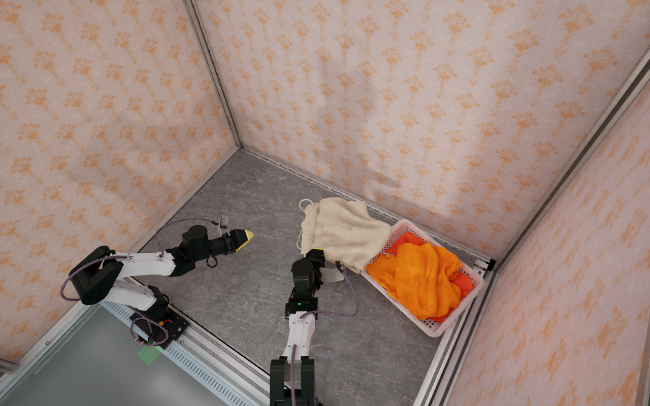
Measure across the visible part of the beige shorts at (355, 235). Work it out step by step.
Actual span: about 28.8 cm
Opposite edges: (303, 220), (385, 244)
Span in the image = sqrt((385 - 303)^2 + (244 - 220)^2) = 85 px
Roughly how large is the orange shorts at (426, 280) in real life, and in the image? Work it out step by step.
Actual span: about 25.0 cm
Opposite edges: (397, 249), (452, 307)
Span in the image = sqrt((452 - 397)^2 + (307 - 249)^2) = 80 px
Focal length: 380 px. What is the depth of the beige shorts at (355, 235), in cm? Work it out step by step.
Distance = focal length * actual span / span in the image = 380 * 28.8 / 85 = 128.8 cm
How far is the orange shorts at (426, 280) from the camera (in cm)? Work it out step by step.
Distance = focal length * actual span / span in the image = 380 * 25.0 / 80 = 118.8 cm
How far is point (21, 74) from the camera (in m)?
0.93
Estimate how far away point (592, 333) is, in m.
0.43
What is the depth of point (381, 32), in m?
0.94
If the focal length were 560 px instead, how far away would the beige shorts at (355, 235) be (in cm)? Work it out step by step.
Distance = focal length * actual span / span in the image = 560 * 28.8 / 85 = 189.7 cm
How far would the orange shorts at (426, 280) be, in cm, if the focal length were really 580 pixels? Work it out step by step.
Distance = focal length * actual span / span in the image = 580 * 25.0 / 80 = 181.2 cm
